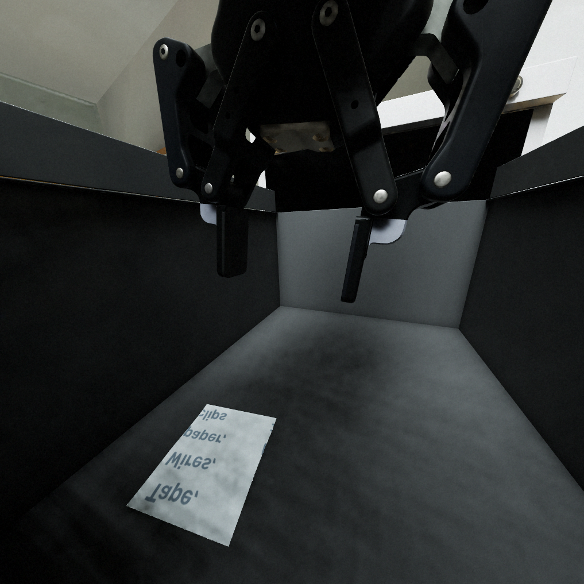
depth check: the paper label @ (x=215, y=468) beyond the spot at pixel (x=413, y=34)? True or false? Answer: True
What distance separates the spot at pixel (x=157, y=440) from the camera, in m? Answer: 0.166 m
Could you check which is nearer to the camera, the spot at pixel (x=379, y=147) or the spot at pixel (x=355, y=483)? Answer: The spot at pixel (x=379, y=147)
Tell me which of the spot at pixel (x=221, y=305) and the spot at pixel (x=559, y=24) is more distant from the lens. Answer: The spot at pixel (x=559, y=24)
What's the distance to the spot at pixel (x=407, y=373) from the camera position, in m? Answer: 0.233 m
